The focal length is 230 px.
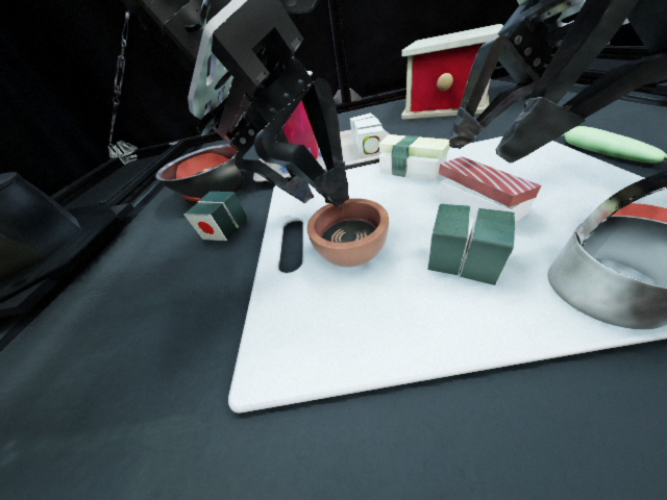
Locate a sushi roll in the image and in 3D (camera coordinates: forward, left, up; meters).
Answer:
[486, 246], at (0.137, -0.091, 0.002)

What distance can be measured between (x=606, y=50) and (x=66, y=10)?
1139 mm

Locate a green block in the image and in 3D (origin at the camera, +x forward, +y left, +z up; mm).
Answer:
(225, 200), at (253, 119, 55)

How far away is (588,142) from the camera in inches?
10.07

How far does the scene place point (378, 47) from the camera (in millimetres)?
526

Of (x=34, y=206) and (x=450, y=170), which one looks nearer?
(x=450, y=170)

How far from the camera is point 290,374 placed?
137 mm

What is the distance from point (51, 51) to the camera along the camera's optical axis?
46.9 centimetres

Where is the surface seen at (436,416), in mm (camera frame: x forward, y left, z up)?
(116, -52, -84)

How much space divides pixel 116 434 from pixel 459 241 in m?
0.24

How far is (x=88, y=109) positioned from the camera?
52.7cm

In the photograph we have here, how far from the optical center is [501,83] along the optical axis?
0.52 m

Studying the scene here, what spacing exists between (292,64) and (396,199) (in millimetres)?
163

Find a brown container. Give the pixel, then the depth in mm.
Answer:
(356, 232), 201 mm

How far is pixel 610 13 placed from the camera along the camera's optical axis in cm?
9.9

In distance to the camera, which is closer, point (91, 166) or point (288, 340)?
point (288, 340)

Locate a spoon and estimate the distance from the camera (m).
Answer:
(624, 145), 0.232 m

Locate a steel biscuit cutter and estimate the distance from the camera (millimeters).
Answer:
(598, 280), 118 millimeters

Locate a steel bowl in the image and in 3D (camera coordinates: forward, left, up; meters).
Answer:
(203,181), at (0.301, 0.171, 0.090)

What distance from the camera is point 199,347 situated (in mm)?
168

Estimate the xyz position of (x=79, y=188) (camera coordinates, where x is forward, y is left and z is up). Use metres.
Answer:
(0.483, 0.535, 0.131)

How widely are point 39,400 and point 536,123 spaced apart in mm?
368

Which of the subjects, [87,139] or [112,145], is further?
[112,145]
